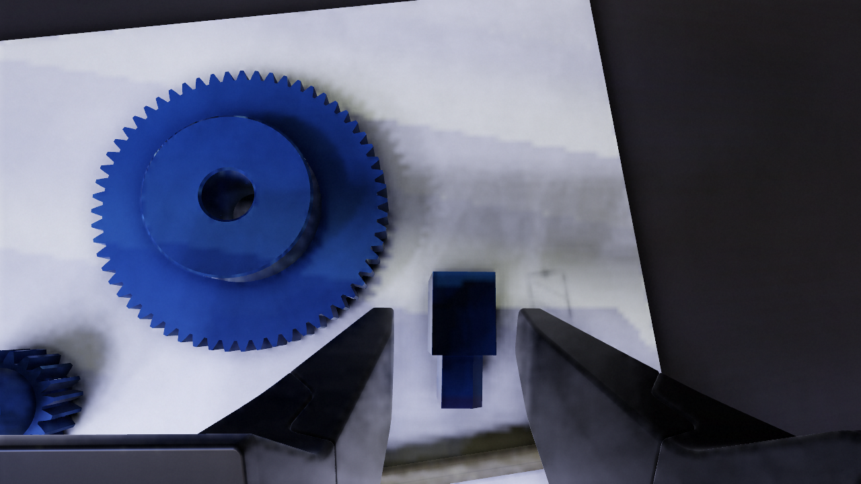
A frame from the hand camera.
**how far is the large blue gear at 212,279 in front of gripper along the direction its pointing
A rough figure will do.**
1 cm

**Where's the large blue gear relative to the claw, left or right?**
left

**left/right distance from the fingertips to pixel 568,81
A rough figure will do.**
right: 3 cm

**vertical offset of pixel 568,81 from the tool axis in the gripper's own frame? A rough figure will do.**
up: 5 cm

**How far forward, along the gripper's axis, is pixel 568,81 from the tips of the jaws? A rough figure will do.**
4 cm

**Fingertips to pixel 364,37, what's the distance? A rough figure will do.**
8 cm

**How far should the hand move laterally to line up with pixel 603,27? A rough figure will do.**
right: 4 cm

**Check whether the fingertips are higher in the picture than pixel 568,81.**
no

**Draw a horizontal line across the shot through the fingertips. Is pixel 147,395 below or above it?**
below

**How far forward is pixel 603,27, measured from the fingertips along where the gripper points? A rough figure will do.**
6 cm

